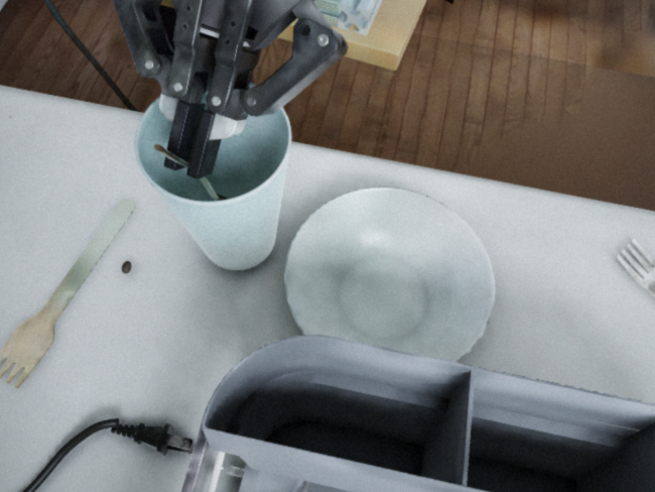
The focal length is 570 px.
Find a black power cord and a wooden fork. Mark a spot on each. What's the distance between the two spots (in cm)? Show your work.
Black power cord: pixel (155, 440), depth ≈ 36.4 cm
Wooden fork: pixel (21, 347), depth ≈ 40.0 cm
Gap in the image plane ≈ 11.7 cm
Depth gap = 40.0 - 36.4 = 3.6 cm
Straight-line distance = √(gap in the image plane² + depth gap²) = √(11.7² + 3.6²) = 12.2 cm
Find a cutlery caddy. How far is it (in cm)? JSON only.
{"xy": [500, 453], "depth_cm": 30.9}
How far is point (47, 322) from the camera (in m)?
0.409
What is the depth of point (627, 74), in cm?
173.6
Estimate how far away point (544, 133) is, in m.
1.633
